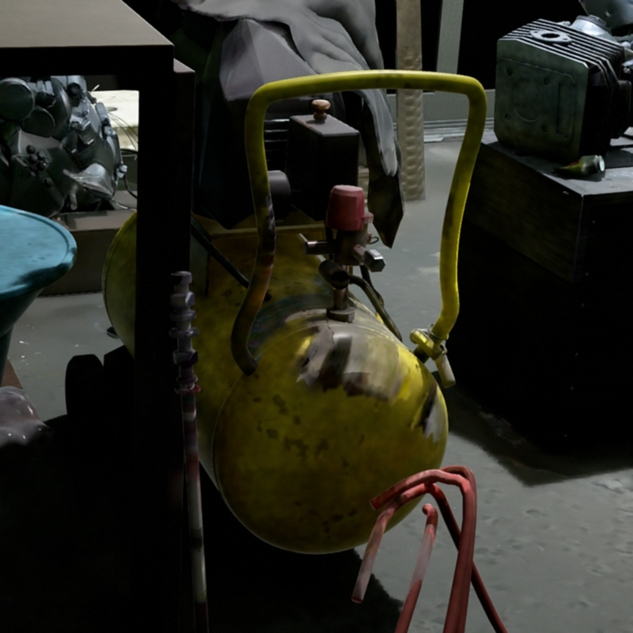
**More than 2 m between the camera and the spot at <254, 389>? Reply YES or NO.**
NO

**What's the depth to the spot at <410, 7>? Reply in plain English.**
The spot at <410, 7> sits 2.74 m from the camera.

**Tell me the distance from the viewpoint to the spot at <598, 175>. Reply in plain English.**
Relative to the camera, the spot at <598, 175> sits at a depth of 1.88 m.

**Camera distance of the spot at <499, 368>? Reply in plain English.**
Measured from the camera, the spot at <499, 368> is 2.01 m away.

